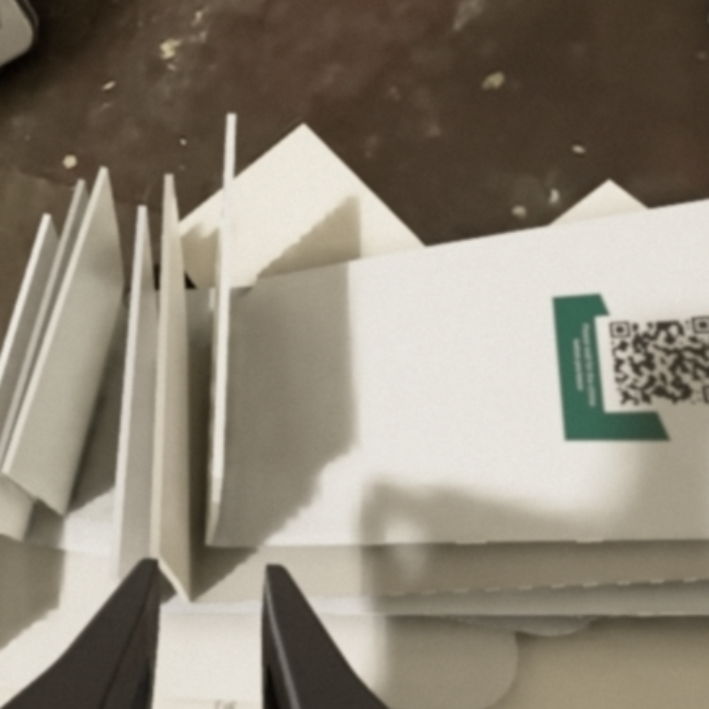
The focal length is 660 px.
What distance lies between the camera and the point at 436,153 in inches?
10.79

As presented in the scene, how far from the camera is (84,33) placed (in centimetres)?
34.9

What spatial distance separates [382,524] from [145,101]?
0.802 feet

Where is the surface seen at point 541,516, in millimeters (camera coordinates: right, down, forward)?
(48, 46, 198)

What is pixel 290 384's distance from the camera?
0.229m

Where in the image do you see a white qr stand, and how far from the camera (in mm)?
[643, 338], 215 mm

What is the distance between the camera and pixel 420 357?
0.224 m

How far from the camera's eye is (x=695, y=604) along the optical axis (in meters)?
0.189

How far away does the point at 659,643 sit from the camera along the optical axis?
198mm

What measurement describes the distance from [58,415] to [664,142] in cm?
22.2

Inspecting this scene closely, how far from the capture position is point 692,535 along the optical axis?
0.627 ft

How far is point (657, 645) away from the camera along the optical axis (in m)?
0.198

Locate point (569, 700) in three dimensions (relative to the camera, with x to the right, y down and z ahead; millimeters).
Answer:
(55, 95, 195)
